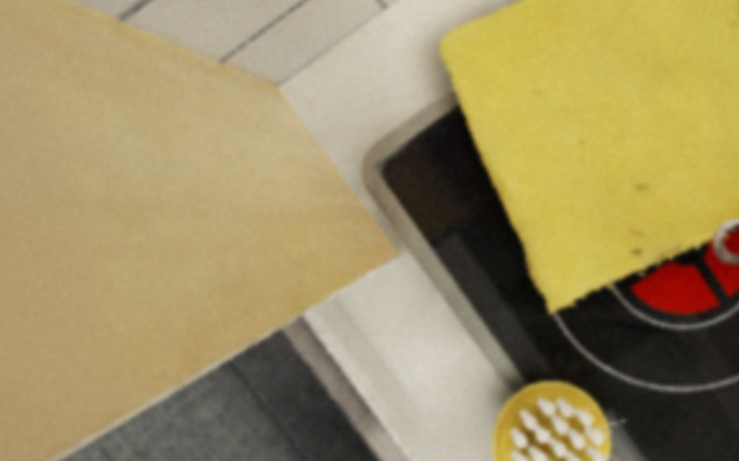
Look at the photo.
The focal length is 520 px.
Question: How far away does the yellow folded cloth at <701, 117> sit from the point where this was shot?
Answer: about 0.148 m

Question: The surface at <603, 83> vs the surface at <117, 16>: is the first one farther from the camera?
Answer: yep

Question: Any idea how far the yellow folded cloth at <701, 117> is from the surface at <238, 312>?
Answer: about 0.149 m

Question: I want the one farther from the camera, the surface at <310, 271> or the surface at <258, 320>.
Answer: the surface at <310, 271>

